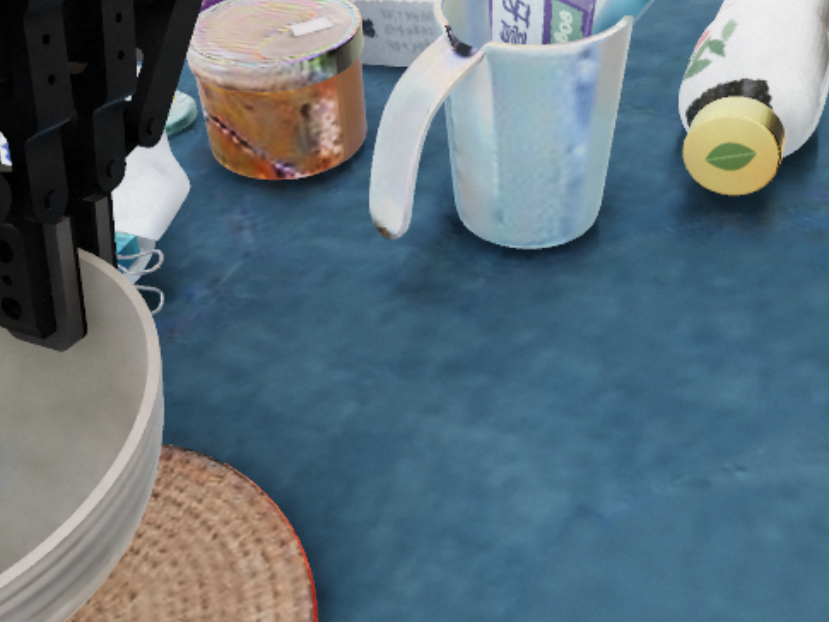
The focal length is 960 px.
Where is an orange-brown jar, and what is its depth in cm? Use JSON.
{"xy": [258, 149], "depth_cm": 46.0}
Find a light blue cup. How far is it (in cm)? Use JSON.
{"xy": [511, 193], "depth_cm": 39.6}
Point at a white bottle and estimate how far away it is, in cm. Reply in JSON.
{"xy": [781, 17], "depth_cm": 44.1}
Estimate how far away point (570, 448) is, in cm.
33.4
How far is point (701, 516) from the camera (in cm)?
30.9
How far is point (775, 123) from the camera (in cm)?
40.4
